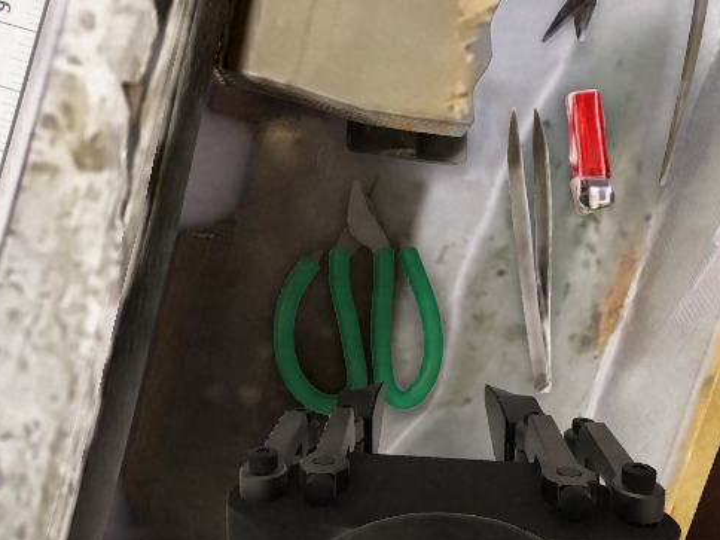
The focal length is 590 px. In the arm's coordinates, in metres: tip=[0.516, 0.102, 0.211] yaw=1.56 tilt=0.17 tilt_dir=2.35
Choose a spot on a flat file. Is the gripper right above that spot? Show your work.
Flat file: at (690, 49)
Where the gripper would land: (406, 351)
Error right in the image ≈ 0.179 m
Error up in the image ≈ 0.192 m
Image right, in the arm's axes = (cos(yaw), sin(yaw)) = (cos(1.56), sin(1.56)) = (0.011, 1.000)
Image up, in the arm's axes = (-sin(yaw), cos(yaw)) = (-1.000, 0.011)
Move = error right × image right + error up × image up = 0.179 × (0.011, 1.000) + 0.192 × (-1.000, 0.011) = (-0.190, 0.181) m
Target = tip + move = (0.516, 0.102) + (-0.190, 0.181) = (0.326, 0.283) m
Length of the move = √((-0.190)² + 0.181²) = 0.262 m
Lined up (within 0.02 m)? 0.262 ≥ 0.02, so no
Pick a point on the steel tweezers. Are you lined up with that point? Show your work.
Steel tweezers: at (534, 298)
Where the gripper would land: (406, 351)
Error right in the image ≈ 0.080 m
Error up in the image ≈ 0.034 m
Image right, in the arm's axes = (cos(yaw), sin(yaw)) = (cos(1.56), sin(1.56)) = (0.011, 1.000)
Image up, in the arm's axes = (-sin(yaw), cos(yaw)) = (-1.000, 0.011)
Move = error right × image right + error up × image up = 0.080 × (0.011, 1.000) + 0.034 × (-1.000, 0.011) = (-0.033, 0.080) m
Target = tip + move = (0.516, 0.102) + (-0.033, 0.080) = (0.483, 0.182) m
Length of the move = √((-0.033)² + 0.080²) = 0.087 m
Lined up (within 0.02 m)? 0.087 ≥ 0.02, so no
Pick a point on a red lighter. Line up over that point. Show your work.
Red lighter: at (586, 118)
Where the gripper would land: (406, 351)
Error right in the image ≈ 0.108 m
Error up in the image ≈ 0.145 m
Image right, in the arm's axes = (cos(yaw), sin(yaw)) = (cos(1.56), sin(1.56)) = (0.011, 1.000)
Image up, in the arm's axes = (-sin(yaw), cos(yaw)) = (-1.000, 0.011)
Move = error right × image right + error up × image up = 0.108 × (0.011, 1.000) + 0.145 × (-1.000, 0.011) = (-0.144, 0.110) m
Target = tip + move = (0.516, 0.102) + (-0.144, 0.110) = (0.372, 0.212) m
Length of the move = √((-0.144)² + 0.110²) = 0.181 m
Lined up before moving (within 0.02 m)? 0.181 ≥ 0.02, so no
